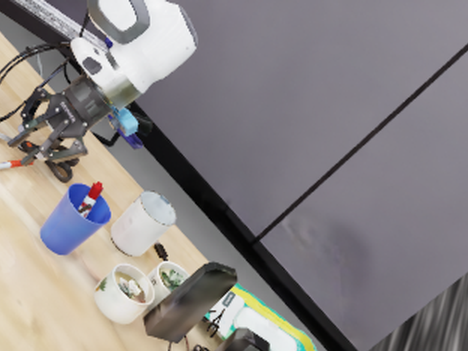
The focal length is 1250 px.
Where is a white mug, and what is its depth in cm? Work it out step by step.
Location: (128, 227)
Endpoints: (117, 248), (166, 199)
Apparent span = √((166 - 117)² + (248 - 199)²) = 69 px
Real span ≈ 11.6 cm
Distance from the camera = focal length · real span / apparent span = 1250 · 11.6 / 69 = 210.1 cm
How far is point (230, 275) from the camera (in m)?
1.935
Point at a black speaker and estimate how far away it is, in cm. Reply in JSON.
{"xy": [165, 323], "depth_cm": 197.4}
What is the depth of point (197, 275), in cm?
192.5
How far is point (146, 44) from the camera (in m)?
1.951
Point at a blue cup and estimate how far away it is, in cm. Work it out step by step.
Location: (68, 231)
Endpoints: (54, 207), (92, 235)
Apparent span = √((92 - 54)² + (235 - 207)²) = 47 px
Real span ≈ 7.3 cm
Distance from the camera = focal length · real span / apparent span = 1250 · 7.3 / 47 = 194.1 cm
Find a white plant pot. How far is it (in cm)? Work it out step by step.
Location: (131, 294)
Endpoints: (105, 276), (141, 311)
Apparent span = √((141 - 105)² + (311 - 276)²) = 50 px
Real span ≈ 7.9 cm
Distance from the camera = focal length · real span / apparent span = 1250 · 7.9 / 50 = 197.5 cm
